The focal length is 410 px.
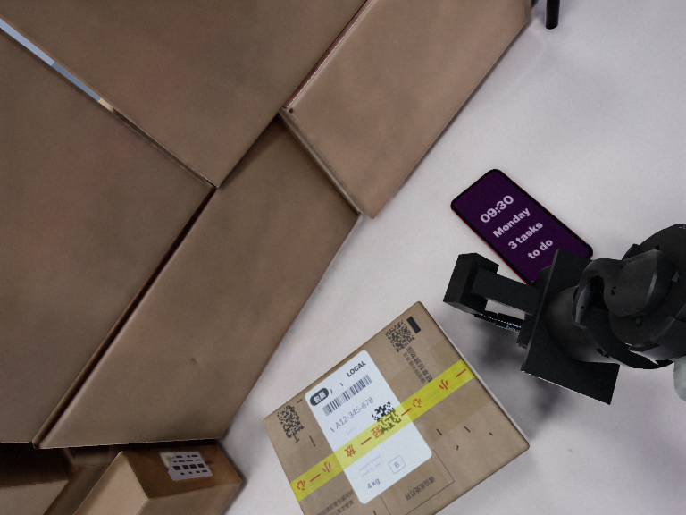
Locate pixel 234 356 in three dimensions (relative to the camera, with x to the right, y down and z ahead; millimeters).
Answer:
(-128, 116, 480)

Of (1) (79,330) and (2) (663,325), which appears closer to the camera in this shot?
(2) (663,325)

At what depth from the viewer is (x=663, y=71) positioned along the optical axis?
0.476m

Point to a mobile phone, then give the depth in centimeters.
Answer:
(480,210), 49.6 centimeters

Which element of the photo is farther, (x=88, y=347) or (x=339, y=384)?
(x=339, y=384)

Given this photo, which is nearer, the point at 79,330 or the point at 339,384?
the point at 79,330

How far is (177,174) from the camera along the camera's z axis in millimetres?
325

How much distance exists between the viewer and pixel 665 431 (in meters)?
0.366

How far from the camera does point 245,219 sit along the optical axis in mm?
397

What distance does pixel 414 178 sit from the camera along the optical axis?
1.827 feet

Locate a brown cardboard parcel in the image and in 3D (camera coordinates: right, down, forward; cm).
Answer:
[345,446], at (0.2, 17.1, 36.9)

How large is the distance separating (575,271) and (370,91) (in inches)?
10.19

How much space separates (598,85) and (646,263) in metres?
0.409

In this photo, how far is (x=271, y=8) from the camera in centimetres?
30.3

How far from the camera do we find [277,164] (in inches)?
15.63

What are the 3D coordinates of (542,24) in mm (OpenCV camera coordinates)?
(275, -321, 562)

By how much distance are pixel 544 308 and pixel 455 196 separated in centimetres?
23.8

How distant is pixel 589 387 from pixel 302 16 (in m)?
0.360

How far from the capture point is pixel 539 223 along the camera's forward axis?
18.22 inches
